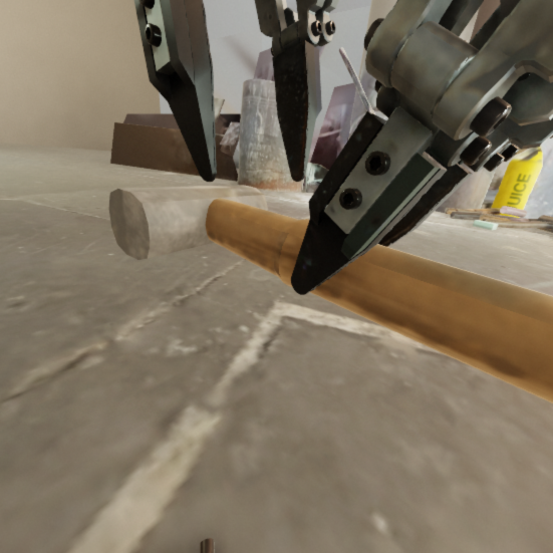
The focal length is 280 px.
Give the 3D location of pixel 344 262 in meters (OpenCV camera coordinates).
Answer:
(0.021, -0.005, 0.080)

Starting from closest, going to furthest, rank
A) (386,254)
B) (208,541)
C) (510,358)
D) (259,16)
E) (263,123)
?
1. (510,358)
2. (386,254)
3. (208,541)
4. (259,16)
5. (263,123)

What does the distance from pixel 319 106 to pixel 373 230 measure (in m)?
0.103

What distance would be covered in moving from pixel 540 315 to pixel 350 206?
0.171ft

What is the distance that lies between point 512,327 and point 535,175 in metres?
1.400

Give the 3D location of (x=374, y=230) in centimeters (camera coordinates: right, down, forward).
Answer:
(2.5, -1.2, 6.7)

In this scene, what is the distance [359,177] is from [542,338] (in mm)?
57

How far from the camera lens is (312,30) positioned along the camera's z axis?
0.411 ft

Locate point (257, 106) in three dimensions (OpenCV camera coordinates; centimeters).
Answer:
(-6.8, -66.2, 107.7)

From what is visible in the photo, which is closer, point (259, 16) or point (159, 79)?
point (159, 79)

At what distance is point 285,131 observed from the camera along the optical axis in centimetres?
14.4

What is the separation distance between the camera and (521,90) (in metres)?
0.045

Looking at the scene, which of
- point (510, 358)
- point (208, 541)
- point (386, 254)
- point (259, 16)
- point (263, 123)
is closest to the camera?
point (510, 358)

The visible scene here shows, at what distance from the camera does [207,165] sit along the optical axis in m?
0.104

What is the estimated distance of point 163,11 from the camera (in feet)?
0.279

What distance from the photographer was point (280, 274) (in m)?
0.111

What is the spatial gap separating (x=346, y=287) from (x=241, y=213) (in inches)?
2.42

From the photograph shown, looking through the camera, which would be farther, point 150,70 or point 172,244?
point 172,244

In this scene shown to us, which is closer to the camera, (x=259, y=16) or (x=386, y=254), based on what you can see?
(x=386, y=254)

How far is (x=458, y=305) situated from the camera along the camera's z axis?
7.1 centimetres

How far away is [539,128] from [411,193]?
52 millimetres

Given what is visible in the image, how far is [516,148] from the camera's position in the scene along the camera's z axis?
0.086 m

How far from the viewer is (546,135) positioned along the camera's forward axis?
0.239ft
